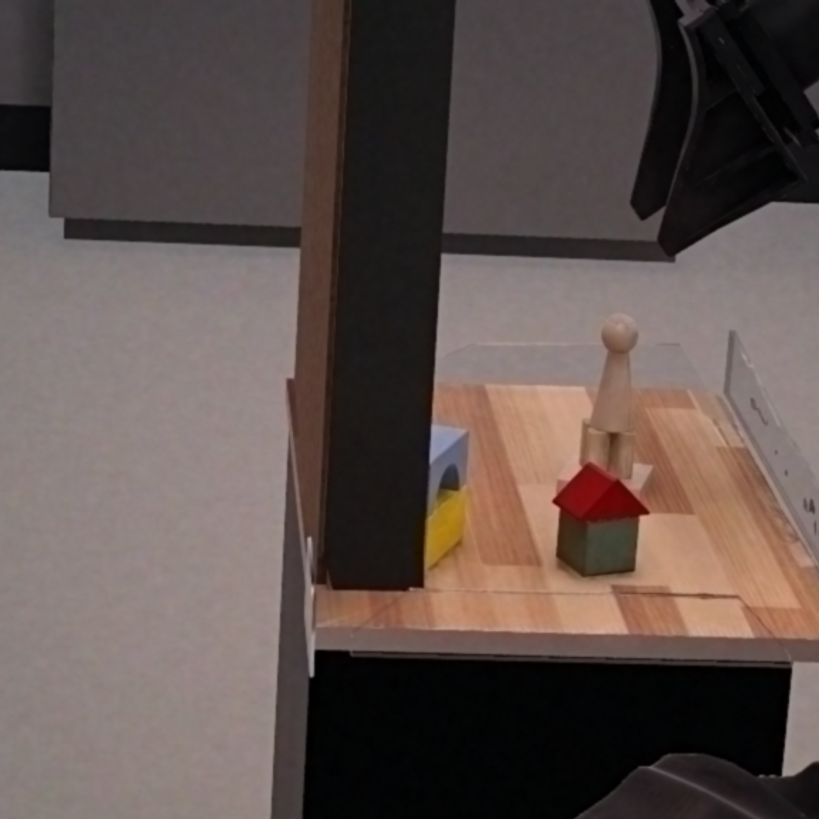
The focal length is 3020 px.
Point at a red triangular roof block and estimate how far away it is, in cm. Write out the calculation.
Pixel: (590, 489)
Endpoints: (591, 520), (619, 480)
Size in the image = √((619 - 591)² + (520 - 480)²) = 49 px
Real size ≈ 2.3 cm
Depth = focal length × real size / size in the image = 3020 × 2.3 / 49 = 141.8 cm
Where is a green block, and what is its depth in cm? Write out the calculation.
Pixel: (580, 549)
Endpoints: (557, 541), (636, 549)
Size in the image = √((636 - 557)² + (549 - 541)²) = 79 px
Real size ≈ 4.0 cm
Depth = focal length × real size / size in the image = 3020 × 4.0 / 79 = 152.9 cm
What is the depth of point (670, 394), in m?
1.774
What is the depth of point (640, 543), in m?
1.522
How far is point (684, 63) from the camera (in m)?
1.575
